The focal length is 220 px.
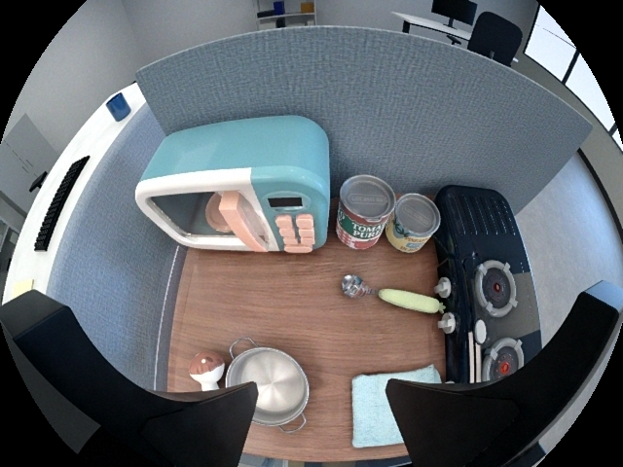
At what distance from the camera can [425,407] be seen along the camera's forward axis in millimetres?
60

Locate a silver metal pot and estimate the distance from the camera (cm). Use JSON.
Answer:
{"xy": [274, 377], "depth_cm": 23.5}

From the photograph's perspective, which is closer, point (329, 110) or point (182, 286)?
point (329, 110)

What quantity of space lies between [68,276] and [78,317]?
5.7cm

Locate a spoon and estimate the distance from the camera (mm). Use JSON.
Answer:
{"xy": [355, 289], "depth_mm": 282}

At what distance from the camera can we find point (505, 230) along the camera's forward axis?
0.263 meters

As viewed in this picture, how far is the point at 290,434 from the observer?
198mm

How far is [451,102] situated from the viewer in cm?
19.6

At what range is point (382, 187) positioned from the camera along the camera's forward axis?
26.4cm

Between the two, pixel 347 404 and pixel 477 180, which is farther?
pixel 477 180

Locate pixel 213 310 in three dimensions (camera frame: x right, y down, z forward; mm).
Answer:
(-136, 108, 278)

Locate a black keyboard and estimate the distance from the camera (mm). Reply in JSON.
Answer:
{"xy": [77, 165], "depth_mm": 435}

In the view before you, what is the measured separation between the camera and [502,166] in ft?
0.877

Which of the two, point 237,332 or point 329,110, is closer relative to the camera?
point 329,110

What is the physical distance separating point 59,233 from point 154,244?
417 millimetres

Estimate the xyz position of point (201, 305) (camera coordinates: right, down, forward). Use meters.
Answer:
(-0.156, 0.104, 0.281)

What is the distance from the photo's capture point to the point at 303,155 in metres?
0.189

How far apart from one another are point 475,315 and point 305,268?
0.236 m

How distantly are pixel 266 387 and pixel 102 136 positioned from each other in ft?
3.184

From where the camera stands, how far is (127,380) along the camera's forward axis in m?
0.025
